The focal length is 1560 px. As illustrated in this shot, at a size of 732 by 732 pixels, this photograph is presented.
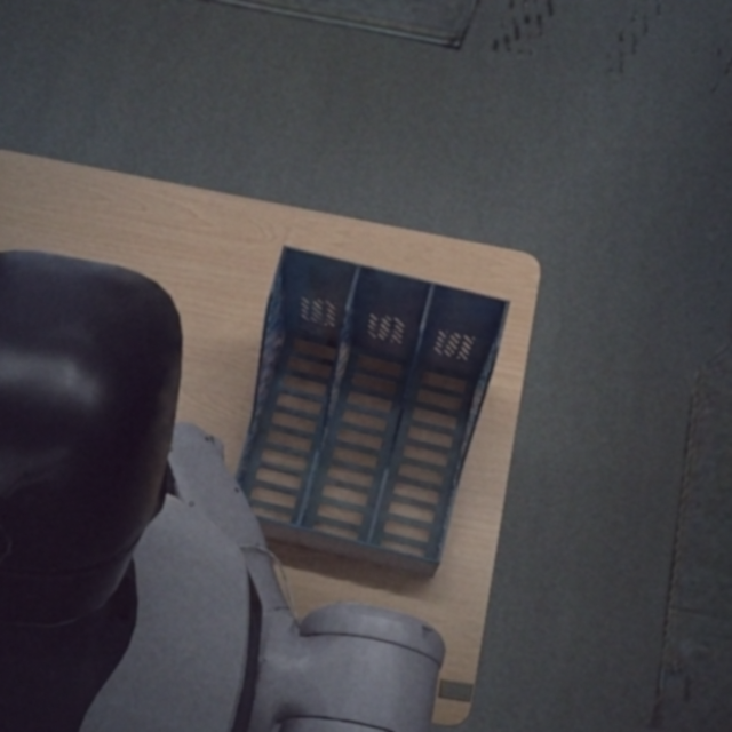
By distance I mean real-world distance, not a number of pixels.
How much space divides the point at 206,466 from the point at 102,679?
20.20 inches

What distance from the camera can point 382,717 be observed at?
44.76 inches

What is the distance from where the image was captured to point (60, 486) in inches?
33.48

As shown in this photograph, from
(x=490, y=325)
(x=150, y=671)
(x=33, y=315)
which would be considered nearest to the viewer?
(x=33, y=315)

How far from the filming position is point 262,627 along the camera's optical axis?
3.840ft

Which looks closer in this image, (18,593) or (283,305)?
(18,593)

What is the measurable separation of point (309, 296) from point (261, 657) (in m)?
0.709

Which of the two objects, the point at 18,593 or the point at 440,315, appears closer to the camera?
the point at 18,593

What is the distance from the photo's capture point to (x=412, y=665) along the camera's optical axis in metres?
1.161

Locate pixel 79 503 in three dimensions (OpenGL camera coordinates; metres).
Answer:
(-0.159, -0.076, -0.863)

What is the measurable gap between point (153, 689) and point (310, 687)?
139mm

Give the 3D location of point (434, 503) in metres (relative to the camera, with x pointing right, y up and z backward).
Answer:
(0.082, -0.165, -1.865)

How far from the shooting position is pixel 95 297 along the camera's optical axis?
90.0 centimetres

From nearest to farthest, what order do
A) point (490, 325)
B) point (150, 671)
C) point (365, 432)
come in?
point (150, 671) → point (490, 325) → point (365, 432)

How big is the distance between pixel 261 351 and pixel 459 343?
0.253 m

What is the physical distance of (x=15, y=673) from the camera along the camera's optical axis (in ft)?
3.326

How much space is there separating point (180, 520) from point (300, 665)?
0.140 meters

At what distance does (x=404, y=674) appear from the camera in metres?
1.154

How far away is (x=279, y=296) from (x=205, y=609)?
68.5 centimetres

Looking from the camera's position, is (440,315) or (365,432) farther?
(365,432)

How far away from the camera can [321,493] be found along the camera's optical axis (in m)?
1.861

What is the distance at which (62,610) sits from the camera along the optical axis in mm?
932

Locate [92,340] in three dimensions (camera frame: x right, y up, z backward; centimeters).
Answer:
(-15.3, 1.4, -87.0)
